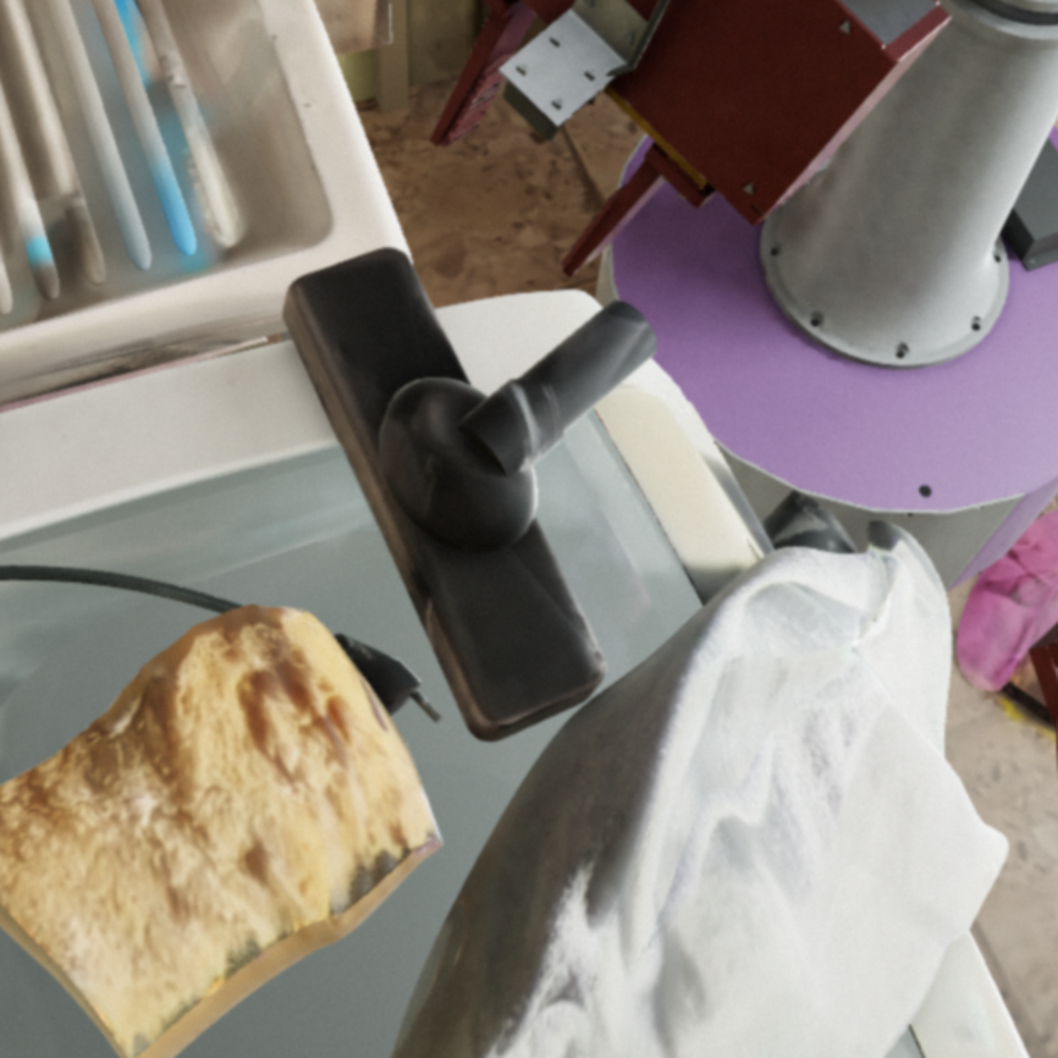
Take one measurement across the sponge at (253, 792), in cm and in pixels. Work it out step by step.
True size ≈ 15.9 cm
Edges: (44, 968), (375, 692)
Size in pixels = √((375 - 44)² + (968 - 692)²) = 431 px
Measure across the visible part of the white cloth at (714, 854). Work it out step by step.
True size ≈ 20.0 cm
Edges: (545, 747), (927, 990)
Size in pixels = √((927 - 545)² + (990 - 747)²) = 453 px
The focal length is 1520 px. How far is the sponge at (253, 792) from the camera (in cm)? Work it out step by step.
Distance from the camera = focal length × true size / size in pixels = 1520 × 15.9 / 431 = 56.1 cm
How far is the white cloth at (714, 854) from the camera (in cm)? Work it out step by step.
Distance from the camera = focal length × true size / size in pixels = 1520 × 20.0 / 453 = 67.1 cm
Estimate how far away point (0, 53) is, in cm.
91.7
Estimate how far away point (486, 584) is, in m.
0.685
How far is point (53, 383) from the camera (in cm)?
78.0
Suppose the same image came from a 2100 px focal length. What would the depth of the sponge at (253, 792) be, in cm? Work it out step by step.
Distance from the camera = focal length × true size / size in pixels = 2100 × 15.9 / 431 = 77.5 cm
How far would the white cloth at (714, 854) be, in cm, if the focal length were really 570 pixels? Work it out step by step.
Distance from the camera = focal length × true size / size in pixels = 570 × 20.0 / 453 = 25.2 cm
